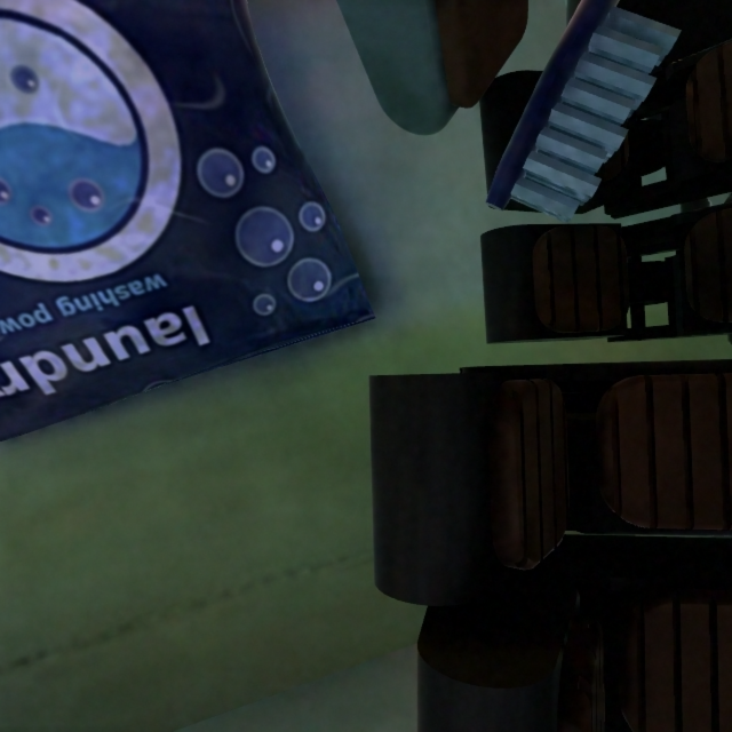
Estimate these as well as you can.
[INFO] the point at (x=190, y=215) distance from viewpoint: 16 centimeters
[INFO] the point at (x=130, y=169)-the point at (x=520, y=286) closer to camera: the point at (x=520, y=286)
[INFO] farthest of the point at (x=421, y=471) and the point at (x=39, y=387): the point at (x=39, y=387)
[INFO] the point at (x=490, y=694) depth value: 4 centimeters
[INFO] viewer distance to the point at (x=108, y=400): 20 centimeters
